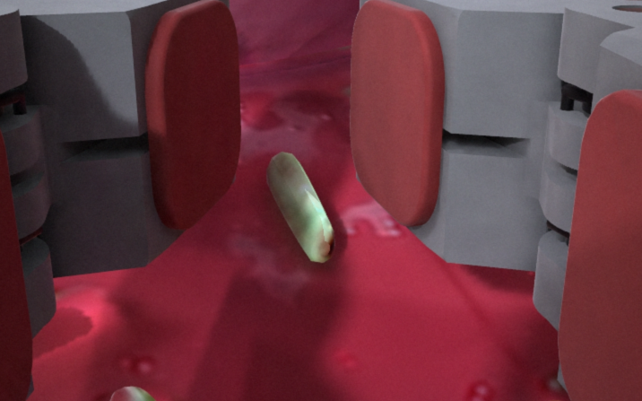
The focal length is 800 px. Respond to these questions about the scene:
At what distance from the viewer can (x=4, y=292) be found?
7.0 cm

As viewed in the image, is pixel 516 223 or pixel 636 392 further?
pixel 516 223

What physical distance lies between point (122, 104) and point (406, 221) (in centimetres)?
4.3

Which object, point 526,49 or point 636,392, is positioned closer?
point 636,392

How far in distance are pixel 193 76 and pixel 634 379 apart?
0.071m

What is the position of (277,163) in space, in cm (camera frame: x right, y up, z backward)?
(-0.9, 0.8, -16.5)

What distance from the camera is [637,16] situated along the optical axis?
0.272ft

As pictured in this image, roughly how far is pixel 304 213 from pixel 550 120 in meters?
0.066

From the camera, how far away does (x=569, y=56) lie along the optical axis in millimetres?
88

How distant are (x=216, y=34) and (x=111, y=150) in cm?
2.5

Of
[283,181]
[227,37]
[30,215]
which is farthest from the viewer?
[283,181]

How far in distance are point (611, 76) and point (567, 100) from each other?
25 millimetres

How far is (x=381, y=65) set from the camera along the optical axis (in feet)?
0.387

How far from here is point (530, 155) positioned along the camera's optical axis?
0.336 ft

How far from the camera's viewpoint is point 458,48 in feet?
0.327

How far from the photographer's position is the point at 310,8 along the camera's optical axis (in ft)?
0.609

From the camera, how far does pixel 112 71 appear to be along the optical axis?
0.322 ft

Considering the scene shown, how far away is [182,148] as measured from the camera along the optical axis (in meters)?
0.110

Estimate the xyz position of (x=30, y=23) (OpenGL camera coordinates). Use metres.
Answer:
(-0.034, 0.021, -0.094)

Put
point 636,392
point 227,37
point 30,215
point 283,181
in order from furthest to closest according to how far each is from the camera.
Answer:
point 283,181, point 227,37, point 30,215, point 636,392

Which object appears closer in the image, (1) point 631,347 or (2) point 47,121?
(1) point 631,347

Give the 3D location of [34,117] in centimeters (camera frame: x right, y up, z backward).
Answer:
(-3.3, 1.0, -9.3)

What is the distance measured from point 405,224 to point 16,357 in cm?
6.0
